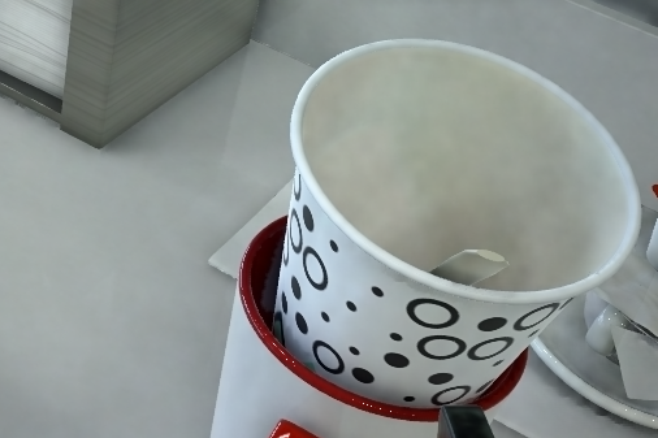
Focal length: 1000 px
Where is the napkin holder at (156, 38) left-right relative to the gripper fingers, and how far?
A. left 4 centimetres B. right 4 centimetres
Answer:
A
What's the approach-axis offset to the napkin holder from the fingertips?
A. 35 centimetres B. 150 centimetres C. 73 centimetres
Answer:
A
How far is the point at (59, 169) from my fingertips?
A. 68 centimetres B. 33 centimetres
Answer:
B
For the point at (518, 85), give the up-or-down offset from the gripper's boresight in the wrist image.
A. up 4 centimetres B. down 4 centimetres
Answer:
A
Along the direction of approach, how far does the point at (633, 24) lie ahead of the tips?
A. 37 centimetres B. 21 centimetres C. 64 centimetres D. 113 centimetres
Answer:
A
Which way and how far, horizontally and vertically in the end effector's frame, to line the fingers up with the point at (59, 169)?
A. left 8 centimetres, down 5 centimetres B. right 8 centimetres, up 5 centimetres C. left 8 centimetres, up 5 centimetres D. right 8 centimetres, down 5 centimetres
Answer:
A
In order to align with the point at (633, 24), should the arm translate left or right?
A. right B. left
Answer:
A
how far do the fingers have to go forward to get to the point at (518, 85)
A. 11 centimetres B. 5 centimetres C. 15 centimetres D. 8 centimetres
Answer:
A
